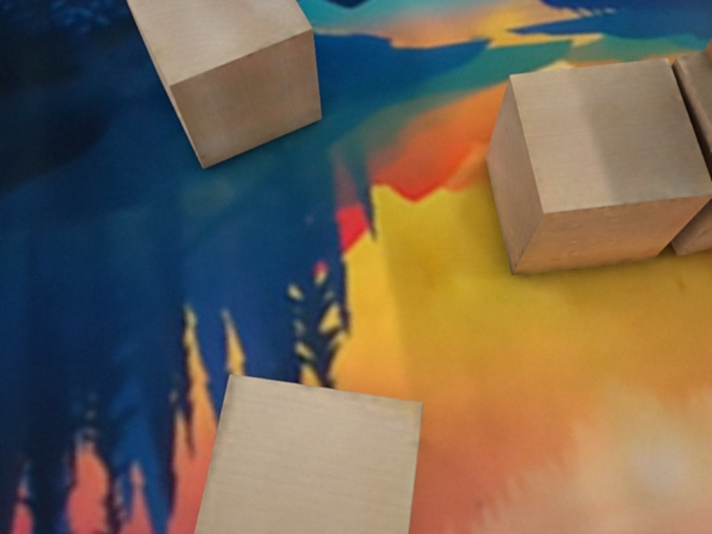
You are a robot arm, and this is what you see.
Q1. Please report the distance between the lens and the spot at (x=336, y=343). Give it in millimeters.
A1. 283

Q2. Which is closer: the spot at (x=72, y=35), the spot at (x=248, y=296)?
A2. spot at (x=248, y=296)

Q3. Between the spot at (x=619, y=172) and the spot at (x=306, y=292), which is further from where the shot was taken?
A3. spot at (x=306, y=292)

